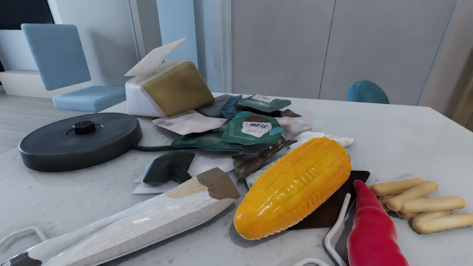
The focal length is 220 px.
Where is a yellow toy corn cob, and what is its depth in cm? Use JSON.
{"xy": [324, 160], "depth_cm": 16.5}
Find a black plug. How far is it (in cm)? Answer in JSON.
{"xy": [159, 172], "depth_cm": 19.4}
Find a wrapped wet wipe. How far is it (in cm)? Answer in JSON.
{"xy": [185, 210], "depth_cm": 14.8}
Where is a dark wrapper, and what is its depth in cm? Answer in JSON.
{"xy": [245, 162], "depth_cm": 22.1}
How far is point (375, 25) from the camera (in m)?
0.942
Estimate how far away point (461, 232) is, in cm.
16.1
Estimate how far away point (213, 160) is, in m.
0.240
